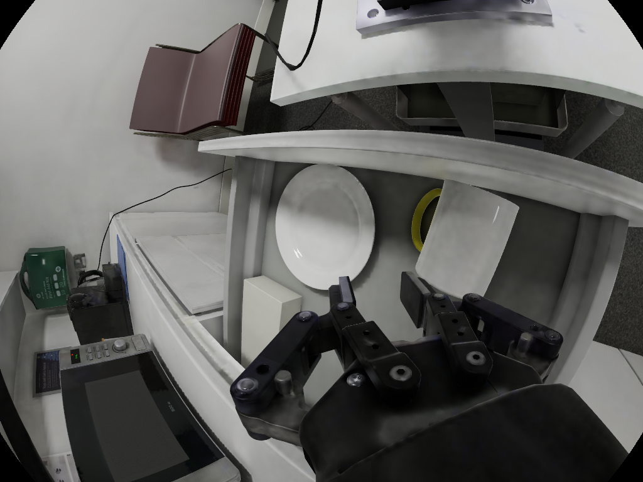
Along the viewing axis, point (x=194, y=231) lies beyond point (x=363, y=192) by 76.4 centimetres.
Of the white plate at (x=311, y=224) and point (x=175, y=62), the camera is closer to the white plate at (x=311, y=224).
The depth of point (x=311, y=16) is 31.7 centimetres.
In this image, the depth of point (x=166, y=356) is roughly 43.2 centimetres.
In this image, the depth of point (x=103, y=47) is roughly 77.8 centimetres.
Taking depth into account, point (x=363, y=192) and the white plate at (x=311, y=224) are 11.2 centimetres apart.
